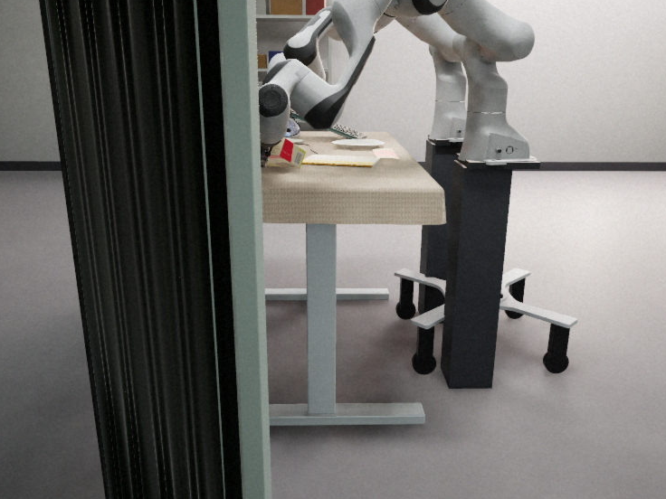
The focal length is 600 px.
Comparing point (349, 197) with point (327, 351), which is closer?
point (349, 197)

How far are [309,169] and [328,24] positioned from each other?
0.46 m

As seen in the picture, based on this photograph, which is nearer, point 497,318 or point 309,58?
point 309,58

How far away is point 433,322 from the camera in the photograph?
1932mm

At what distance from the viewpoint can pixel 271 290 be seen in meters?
2.65

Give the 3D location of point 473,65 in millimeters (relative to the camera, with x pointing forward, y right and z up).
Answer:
(1674, 397, 519)

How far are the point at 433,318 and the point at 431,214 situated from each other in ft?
2.03

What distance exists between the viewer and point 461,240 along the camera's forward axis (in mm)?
1766

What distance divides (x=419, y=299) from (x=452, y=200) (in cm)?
73.2

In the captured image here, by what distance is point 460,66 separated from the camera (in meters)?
2.19

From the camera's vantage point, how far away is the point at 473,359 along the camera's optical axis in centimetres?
188.7

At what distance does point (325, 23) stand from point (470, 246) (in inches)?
31.02

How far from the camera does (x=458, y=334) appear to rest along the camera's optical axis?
1859mm

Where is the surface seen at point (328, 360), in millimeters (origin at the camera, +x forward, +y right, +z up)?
(1671, -11, -311)

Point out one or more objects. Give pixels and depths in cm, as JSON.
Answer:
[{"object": "notebook", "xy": [367, 160], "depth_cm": 175.5}]

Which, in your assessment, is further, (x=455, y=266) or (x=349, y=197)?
(x=455, y=266)

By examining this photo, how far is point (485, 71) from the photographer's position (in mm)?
1680

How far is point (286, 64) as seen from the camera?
1317 mm
